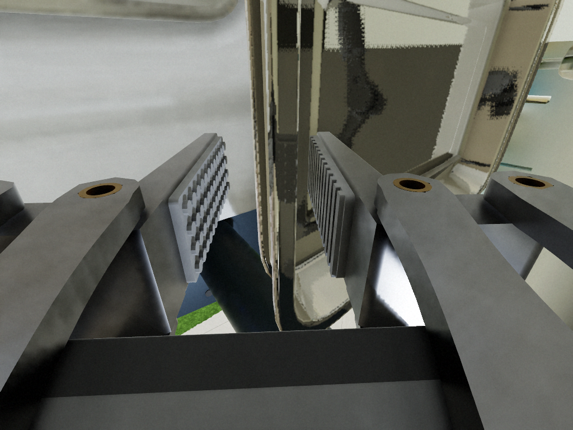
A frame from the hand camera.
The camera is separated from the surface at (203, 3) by 9.0 in.
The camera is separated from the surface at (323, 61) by 4.7 in.
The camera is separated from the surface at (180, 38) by 9.0 in.
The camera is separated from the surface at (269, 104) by 2.9 in.
